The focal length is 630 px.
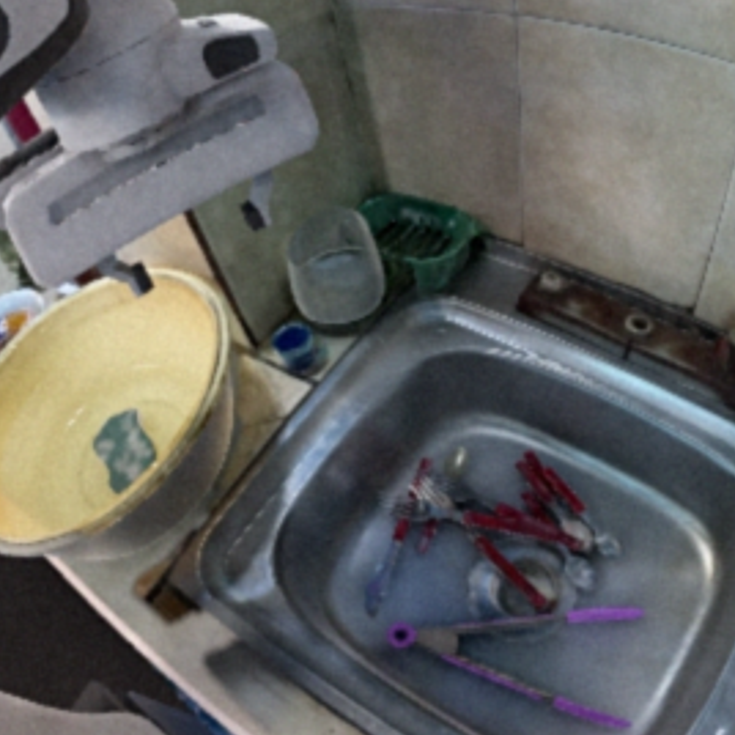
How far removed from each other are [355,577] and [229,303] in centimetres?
31.2

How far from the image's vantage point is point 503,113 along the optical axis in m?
0.563

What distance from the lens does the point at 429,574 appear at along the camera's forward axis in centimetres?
61.0

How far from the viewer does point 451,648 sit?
0.535m

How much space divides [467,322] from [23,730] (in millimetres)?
558

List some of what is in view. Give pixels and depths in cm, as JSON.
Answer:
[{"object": "water basin", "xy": [100, 407], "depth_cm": 60.6}, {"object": "round basin", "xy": [198, 470], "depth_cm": 52.4}]

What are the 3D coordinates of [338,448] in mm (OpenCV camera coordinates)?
(-28, 79, 608)

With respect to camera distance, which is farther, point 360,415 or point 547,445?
point 547,445

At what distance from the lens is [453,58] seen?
21.62 inches

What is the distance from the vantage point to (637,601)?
1.778ft

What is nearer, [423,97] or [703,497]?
[703,497]

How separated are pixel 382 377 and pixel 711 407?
0.330 metres

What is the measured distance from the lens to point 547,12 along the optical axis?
456mm

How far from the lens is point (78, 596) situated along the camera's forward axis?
4.977 feet

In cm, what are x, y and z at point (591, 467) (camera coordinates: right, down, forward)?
(24.3, 10.4, 64.4)

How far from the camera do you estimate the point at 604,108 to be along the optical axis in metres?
0.490

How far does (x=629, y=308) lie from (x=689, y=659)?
0.355 meters
